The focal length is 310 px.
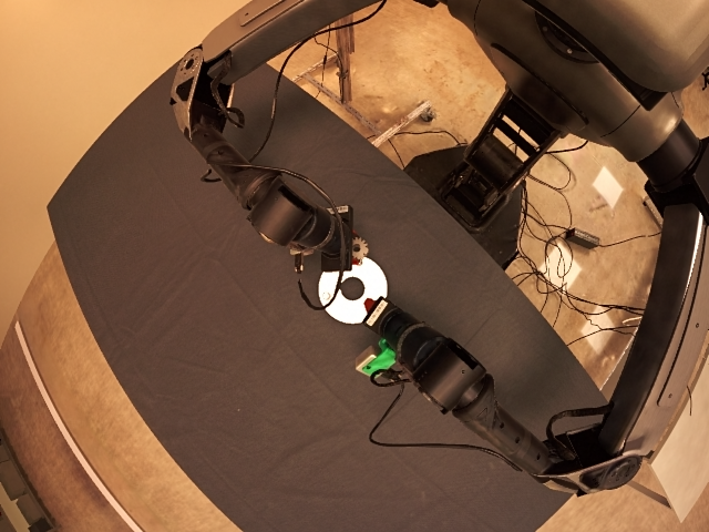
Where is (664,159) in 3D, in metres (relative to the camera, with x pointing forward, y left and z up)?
(0.199, -0.331, 0.114)

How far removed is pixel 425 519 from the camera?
53.2 cm

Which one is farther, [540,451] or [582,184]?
[582,184]

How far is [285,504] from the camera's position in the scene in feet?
1.807

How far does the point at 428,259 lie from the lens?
25.03 inches

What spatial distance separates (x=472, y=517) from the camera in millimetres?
526

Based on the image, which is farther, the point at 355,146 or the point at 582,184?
the point at 582,184

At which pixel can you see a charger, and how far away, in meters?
[594,241], 1.424 meters

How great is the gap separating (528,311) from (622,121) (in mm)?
489

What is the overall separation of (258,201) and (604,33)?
0.356 m

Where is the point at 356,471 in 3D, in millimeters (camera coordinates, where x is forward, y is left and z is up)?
(563, -4, -439)

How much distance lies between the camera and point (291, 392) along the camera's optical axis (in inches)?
23.58

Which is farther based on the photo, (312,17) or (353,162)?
(353,162)

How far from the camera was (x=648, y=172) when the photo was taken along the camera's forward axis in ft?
0.758

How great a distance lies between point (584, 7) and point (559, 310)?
175.8cm

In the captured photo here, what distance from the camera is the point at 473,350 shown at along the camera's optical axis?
0.599 m

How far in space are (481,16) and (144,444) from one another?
7.628 ft

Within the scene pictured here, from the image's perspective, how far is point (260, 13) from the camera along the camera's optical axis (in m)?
0.303
